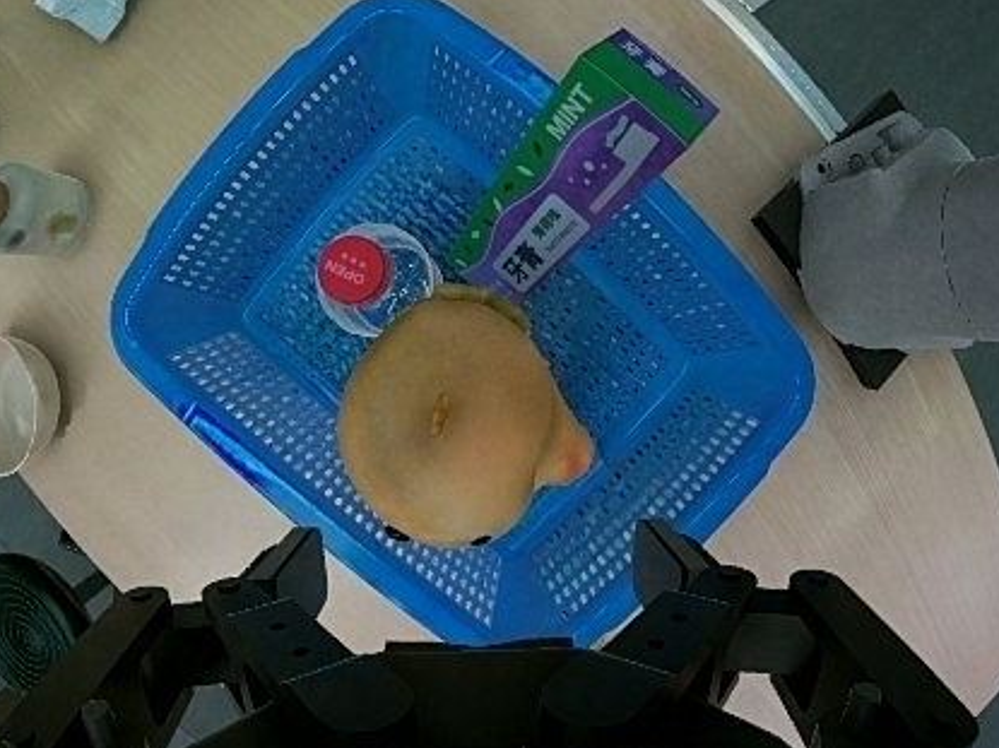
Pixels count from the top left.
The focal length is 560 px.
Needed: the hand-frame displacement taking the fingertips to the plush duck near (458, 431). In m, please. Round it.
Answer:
left: 0.01 / up: 0.03 / forward: 0.03
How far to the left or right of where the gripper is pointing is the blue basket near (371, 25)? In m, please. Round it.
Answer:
left: 0.06
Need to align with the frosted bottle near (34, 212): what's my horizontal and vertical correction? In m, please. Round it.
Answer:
left: 0.31 / up: 0.17
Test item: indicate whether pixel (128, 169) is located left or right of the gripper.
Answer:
left
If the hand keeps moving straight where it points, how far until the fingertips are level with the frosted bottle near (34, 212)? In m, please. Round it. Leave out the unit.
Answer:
0.17
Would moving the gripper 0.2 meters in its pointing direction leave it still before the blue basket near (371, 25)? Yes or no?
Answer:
No.
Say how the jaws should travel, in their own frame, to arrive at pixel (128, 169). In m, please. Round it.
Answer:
left: 0.28 / up: 0.21 / forward: 0.24
